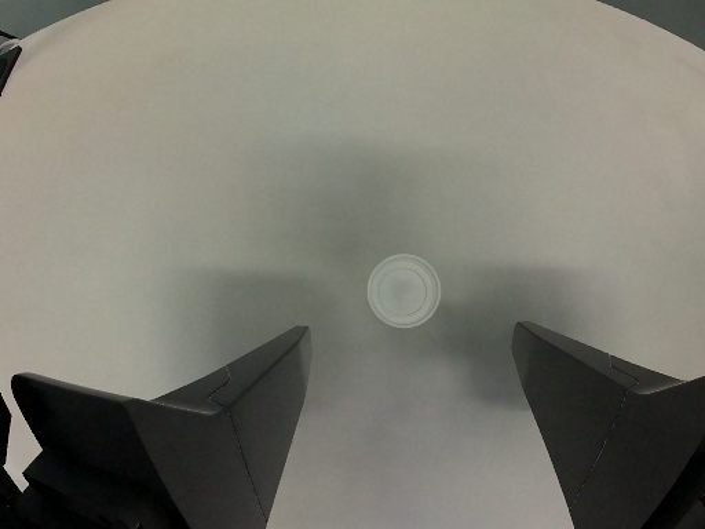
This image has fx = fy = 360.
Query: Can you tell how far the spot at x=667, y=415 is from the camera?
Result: The depth is 0.039 m.
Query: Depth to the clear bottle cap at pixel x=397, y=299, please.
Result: It's roughly 0.154 m from the lens.
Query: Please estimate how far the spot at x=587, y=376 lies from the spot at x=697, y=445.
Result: Estimated: 0.032 m.
